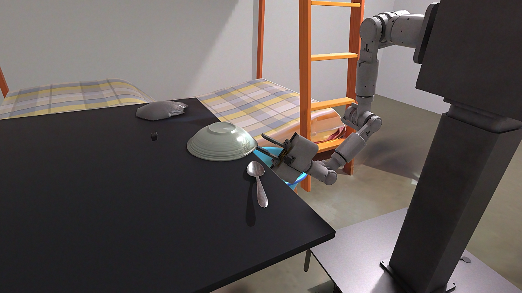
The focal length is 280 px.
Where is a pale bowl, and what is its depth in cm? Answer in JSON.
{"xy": [213, 137], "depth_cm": 77.9}
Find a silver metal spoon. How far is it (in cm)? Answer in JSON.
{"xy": [251, 169], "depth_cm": 71.4}
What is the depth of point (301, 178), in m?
1.30
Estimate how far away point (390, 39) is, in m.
0.90
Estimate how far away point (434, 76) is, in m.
0.72
